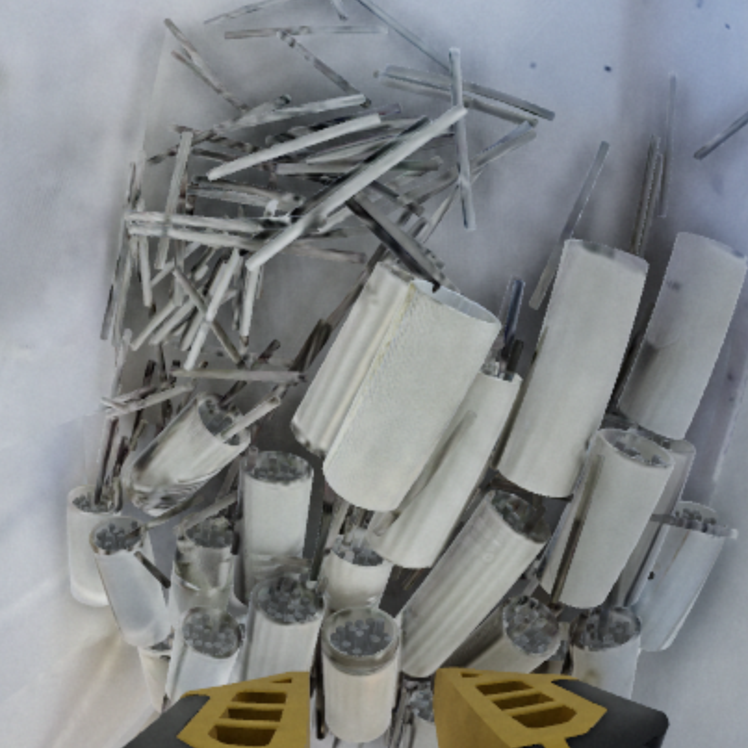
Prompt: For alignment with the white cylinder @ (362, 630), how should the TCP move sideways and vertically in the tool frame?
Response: Left: 0.2 cm, up: 1.4 cm

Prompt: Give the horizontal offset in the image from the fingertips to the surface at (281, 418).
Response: Left: 2.5 cm

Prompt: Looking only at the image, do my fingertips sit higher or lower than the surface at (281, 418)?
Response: Lower

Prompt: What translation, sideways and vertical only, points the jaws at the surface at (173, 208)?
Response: Left: 5.0 cm, up: 12.4 cm

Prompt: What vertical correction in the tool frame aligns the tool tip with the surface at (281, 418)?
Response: Up: 6.9 cm

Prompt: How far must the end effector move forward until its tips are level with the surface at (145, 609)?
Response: About 4.3 cm

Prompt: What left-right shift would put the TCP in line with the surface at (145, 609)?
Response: Left: 7.4 cm

